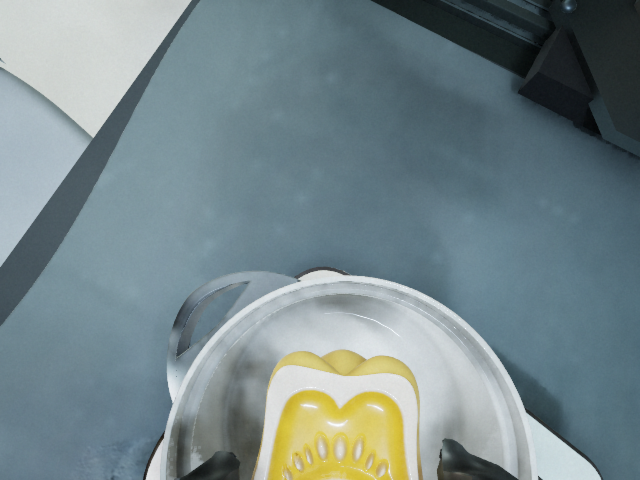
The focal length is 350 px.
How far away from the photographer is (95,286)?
20.9cm

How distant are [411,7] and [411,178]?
12.3 cm

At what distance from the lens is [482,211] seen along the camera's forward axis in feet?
0.707

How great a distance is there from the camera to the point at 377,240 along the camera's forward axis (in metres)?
0.213

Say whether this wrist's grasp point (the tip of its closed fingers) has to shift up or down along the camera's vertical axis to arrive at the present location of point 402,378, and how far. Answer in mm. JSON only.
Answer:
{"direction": "up", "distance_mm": 21}

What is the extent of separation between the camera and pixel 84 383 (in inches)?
7.90

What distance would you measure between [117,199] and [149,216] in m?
0.023

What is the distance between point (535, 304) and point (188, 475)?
0.204 meters

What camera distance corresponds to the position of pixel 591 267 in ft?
0.687

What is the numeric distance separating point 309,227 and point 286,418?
0.465ft

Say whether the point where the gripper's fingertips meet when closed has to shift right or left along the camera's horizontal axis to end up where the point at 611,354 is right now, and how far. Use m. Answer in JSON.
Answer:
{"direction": "right", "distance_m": 0.163}

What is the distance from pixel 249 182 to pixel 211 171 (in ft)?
0.083

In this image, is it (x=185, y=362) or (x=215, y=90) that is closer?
(x=185, y=362)

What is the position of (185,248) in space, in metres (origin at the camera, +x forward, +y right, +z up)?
(0.213, -0.082, -0.005)

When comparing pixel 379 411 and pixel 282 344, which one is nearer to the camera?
pixel 379 411

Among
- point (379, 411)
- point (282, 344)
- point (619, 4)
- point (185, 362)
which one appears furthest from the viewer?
point (619, 4)

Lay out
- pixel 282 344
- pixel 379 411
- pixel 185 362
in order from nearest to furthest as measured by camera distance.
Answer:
pixel 379 411 < pixel 185 362 < pixel 282 344

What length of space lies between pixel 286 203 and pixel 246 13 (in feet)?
0.447

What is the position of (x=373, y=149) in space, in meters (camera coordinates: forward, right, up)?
(0.222, 0.034, 0.057)

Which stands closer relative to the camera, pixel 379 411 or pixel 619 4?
pixel 379 411

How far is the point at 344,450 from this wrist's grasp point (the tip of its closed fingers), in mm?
8

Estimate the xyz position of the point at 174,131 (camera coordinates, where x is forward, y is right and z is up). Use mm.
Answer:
(225, -93, 70)

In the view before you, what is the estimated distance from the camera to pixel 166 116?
226 millimetres

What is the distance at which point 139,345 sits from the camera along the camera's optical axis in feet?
0.669

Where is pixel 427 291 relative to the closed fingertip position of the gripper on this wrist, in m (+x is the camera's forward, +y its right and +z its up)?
(0.121, 0.060, 0.022)

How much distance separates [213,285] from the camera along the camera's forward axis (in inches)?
4.97

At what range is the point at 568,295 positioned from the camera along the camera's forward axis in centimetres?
20.7
